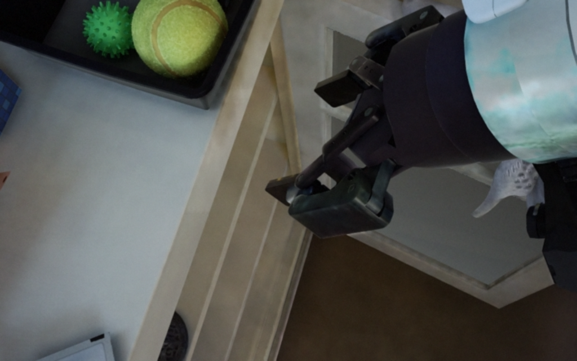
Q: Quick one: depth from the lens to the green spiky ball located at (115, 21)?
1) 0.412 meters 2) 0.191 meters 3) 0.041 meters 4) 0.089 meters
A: 1
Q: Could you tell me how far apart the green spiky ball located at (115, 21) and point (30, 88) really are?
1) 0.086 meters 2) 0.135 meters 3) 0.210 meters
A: 1
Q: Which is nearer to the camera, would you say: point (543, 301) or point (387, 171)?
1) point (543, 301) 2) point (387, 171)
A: 2
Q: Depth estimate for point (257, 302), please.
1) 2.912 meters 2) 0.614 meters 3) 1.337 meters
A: 3
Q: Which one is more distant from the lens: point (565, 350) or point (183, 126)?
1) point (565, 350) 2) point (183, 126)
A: 1
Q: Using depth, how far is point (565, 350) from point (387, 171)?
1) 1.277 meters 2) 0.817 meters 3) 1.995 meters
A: 1
